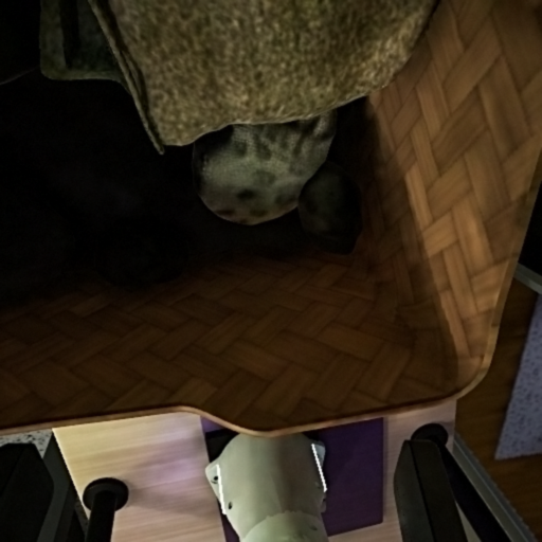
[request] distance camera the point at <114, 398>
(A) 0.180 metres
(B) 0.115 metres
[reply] (A) 0.180 metres
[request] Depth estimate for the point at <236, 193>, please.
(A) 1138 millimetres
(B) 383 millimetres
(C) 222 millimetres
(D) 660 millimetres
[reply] (C) 222 millimetres
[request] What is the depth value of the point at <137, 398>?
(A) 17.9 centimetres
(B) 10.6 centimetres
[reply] (A) 17.9 centimetres
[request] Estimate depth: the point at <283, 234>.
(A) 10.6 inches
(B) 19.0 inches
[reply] (A) 10.6 inches
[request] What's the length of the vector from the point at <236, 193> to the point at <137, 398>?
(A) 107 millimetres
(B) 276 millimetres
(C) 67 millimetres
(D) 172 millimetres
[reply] (A) 107 millimetres
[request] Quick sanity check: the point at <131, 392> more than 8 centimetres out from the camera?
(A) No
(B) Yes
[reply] (B) Yes
